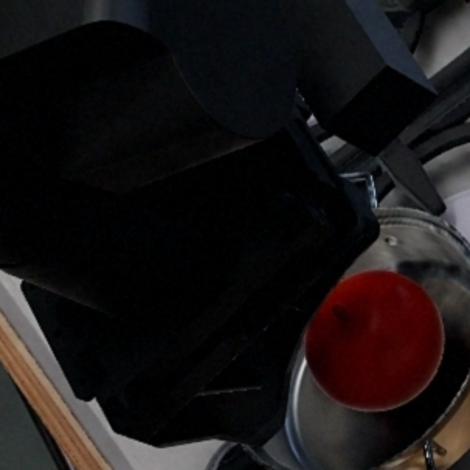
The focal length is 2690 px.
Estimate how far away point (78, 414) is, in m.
0.961
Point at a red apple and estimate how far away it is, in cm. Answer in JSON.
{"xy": [355, 345], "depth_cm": 85.9}
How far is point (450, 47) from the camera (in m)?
0.974
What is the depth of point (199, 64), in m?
0.662
